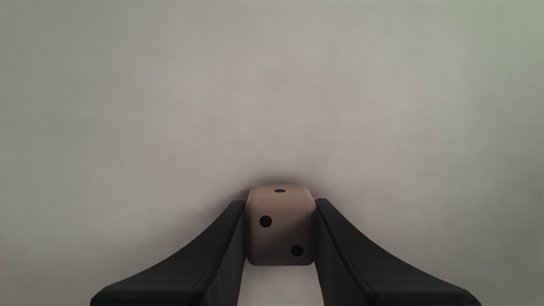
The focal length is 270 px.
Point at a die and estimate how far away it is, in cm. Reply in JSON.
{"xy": [291, 237], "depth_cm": 11.0}
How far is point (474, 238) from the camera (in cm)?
14.2
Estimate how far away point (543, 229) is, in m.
0.14
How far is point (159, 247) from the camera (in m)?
0.14
